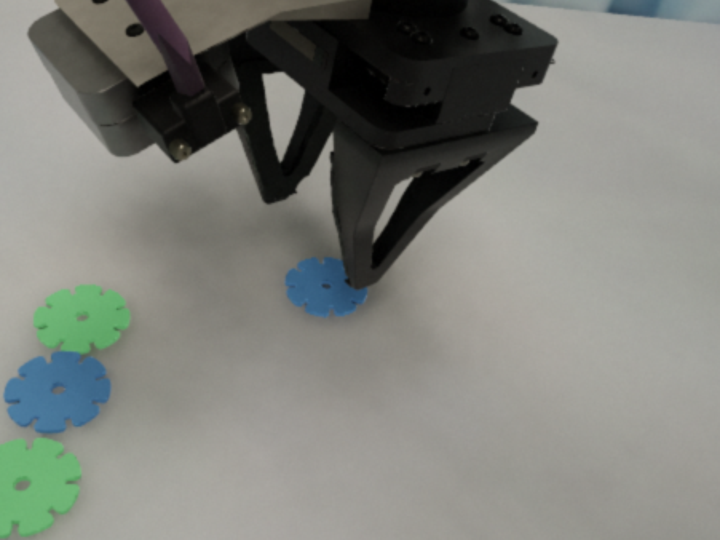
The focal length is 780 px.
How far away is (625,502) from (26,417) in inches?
7.75

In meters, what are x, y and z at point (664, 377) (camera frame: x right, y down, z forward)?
(0.119, 0.042, 0.304)

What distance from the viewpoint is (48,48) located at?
204mm

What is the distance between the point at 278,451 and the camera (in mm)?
256

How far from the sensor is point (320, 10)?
20.1cm

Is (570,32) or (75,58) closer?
(75,58)

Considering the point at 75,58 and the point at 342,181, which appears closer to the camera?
the point at 75,58

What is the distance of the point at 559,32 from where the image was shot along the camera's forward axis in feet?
1.730

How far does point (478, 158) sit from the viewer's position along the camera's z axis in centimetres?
24.8

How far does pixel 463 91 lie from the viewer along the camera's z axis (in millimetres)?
215

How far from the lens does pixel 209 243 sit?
0.325 meters

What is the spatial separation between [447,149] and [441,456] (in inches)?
4.11

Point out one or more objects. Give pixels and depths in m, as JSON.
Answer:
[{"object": "green snowflake block", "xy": [29, 512], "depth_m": 0.227}, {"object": "blue snowflake block", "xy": [320, 299], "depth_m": 0.306}]

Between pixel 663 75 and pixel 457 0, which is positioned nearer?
pixel 457 0

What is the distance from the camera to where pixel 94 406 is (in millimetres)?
256

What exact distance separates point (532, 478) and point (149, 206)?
19.3 cm

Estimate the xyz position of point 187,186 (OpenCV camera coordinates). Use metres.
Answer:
(-0.077, -0.038, 0.351)

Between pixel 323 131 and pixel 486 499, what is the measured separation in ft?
0.487
